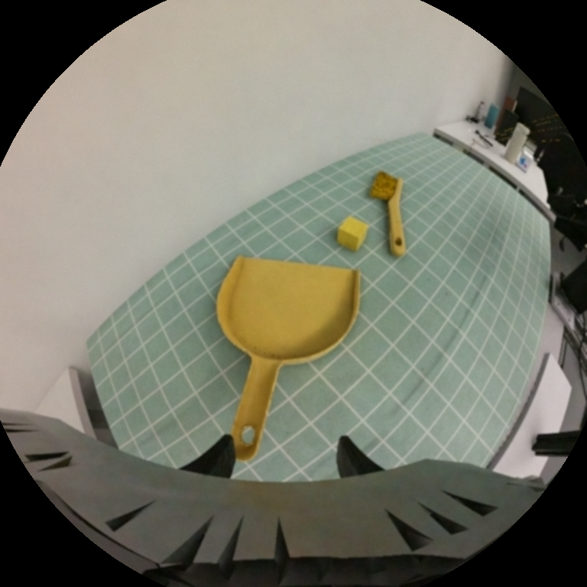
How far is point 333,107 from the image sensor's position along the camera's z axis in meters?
0.331

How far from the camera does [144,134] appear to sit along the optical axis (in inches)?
7.10

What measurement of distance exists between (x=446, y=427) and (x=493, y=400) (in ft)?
0.311

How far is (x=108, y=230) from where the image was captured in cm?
22.8

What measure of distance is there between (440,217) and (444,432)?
15.22 inches

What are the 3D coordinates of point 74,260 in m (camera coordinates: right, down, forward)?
(-0.321, -0.049, 0.206)

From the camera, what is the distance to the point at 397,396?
0.227m

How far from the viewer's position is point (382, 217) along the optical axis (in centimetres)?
36.5

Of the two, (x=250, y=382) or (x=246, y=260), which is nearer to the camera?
(x=250, y=382)

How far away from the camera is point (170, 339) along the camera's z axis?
28.7 centimetres

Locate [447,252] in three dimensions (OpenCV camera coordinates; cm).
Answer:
(27.3, -7.2, 31.9)

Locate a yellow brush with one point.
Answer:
(389,187)

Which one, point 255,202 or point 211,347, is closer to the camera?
point 211,347

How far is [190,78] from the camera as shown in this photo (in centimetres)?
16.0

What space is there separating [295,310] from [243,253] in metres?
0.135

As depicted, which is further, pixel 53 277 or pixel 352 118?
pixel 352 118

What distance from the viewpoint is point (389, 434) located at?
20.6cm

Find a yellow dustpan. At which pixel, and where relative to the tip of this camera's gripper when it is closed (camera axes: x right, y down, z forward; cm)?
(257, 304), offset (-4.4, -8.4, 17.9)

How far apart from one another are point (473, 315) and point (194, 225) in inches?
18.99
